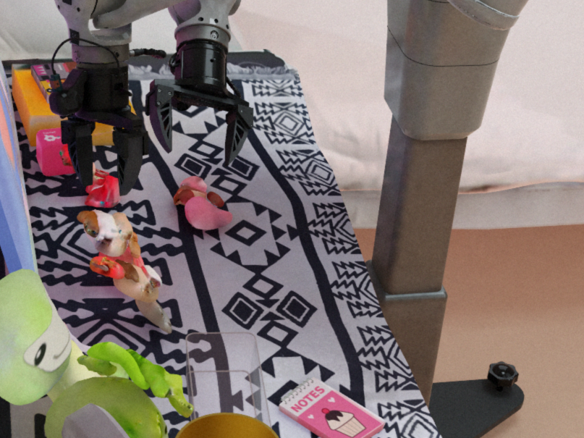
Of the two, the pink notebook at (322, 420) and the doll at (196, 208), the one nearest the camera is the pink notebook.
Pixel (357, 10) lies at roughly 3.64 m from the camera.
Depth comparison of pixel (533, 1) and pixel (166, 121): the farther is pixel (533, 1).
